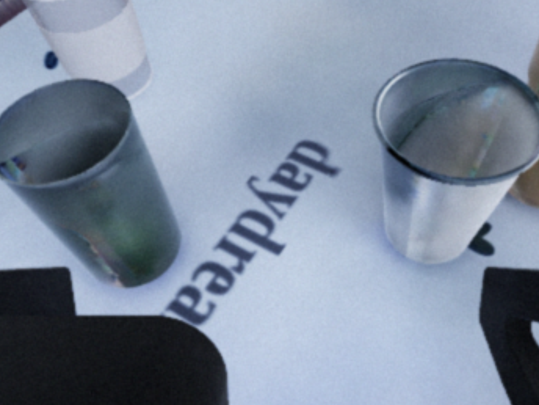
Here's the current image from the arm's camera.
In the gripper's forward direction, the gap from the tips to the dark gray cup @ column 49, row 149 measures 166 mm.
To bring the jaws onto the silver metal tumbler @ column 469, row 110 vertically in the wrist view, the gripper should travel 28 mm up.
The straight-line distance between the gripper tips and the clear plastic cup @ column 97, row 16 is 301 mm.
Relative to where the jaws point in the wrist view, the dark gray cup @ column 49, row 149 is 7 mm up.
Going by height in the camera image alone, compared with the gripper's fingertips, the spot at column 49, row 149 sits higher.
